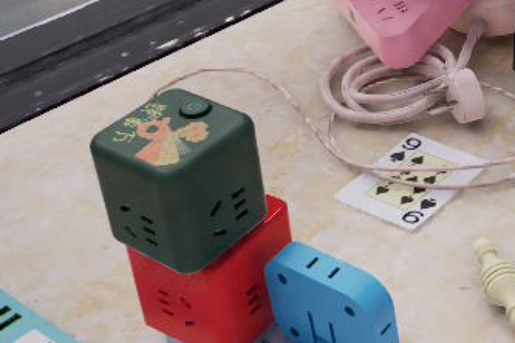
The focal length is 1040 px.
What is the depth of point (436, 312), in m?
0.566
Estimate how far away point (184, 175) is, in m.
0.442
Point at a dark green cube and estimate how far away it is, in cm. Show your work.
Pixel: (155, 163)
Opposite edges: (160, 94), (205, 265)
Apparent size = √((205 − 160)² + (265 − 94)²) = 177 px
Actual size ≈ 8.3 cm
Depth = focal length × actual size ÷ apparent size = 1040 × 8.3 ÷ 177 = 48.8 cm
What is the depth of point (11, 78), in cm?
82.4
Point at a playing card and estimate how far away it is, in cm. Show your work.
Pixel: (410, 207)
Opposite edges: (337, 191), (437, 210)
Apparent size = √((437 − 337)² + (210 − 191)²) = 102 px
Actual size ≈ 6.6 cm
Depth = focal length × actual size ÷ apparent size = 1040 × 6.6 ÷ 102 = 67.3 cm
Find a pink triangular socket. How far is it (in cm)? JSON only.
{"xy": [393, 8], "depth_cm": 78.8}
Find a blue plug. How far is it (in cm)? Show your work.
Pixel: (361, 337)
Opposite edges: (264, 275), (399, 342)
Apparent size = √((399 − 264)² + (342 − 275)²) = 151 px
Actual size ≈ 7.1 cm
Depth = focal length × actual size ÷ apparent size = 1040 × 7.1 ÷ 151 = 48.9 cm
